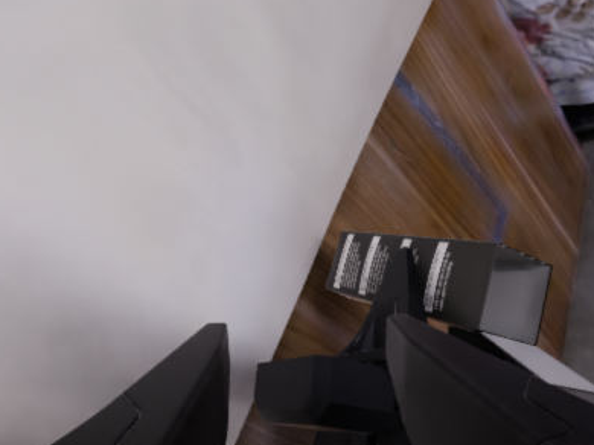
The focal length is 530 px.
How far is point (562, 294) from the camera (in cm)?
74.4
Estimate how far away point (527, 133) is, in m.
0.713
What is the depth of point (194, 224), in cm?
33.5
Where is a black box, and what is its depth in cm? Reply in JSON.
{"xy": [507, 304], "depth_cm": 28.1}
